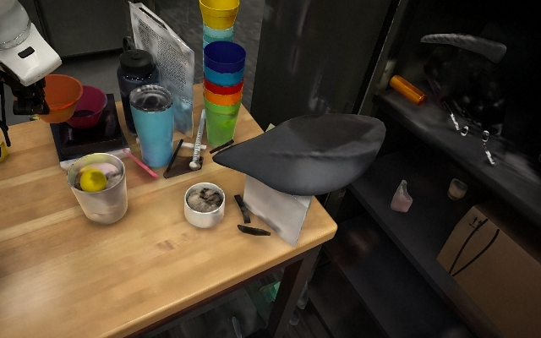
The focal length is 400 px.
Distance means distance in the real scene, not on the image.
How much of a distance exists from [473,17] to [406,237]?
26.25 inches

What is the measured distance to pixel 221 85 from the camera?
0.85 m

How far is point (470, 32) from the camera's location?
1.20m

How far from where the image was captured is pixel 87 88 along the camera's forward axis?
94.7cm

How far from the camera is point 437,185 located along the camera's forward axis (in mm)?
1360

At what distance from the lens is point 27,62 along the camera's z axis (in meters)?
0.56

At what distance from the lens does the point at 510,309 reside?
98.2cm

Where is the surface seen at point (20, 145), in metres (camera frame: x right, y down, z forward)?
(-0.579, -0.054, 0.928)

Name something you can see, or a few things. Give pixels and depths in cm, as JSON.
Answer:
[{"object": "black box", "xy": [104, 137], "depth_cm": 91.7}, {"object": "white syringe", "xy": [194, 164], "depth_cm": 92.5}, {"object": "beige cup", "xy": [103, 205], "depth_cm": 75.9}]

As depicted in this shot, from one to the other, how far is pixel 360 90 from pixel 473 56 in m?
0.29

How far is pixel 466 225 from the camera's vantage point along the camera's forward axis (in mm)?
1027

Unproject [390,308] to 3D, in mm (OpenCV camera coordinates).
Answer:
(428, 498, 1433)

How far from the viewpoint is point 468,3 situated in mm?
1093

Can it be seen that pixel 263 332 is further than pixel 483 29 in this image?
Yes

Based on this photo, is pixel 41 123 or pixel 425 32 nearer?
pixel 41 123

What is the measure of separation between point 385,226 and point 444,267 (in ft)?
0.64

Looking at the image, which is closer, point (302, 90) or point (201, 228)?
point (201, 228)

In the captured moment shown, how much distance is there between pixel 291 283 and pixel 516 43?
0.93m
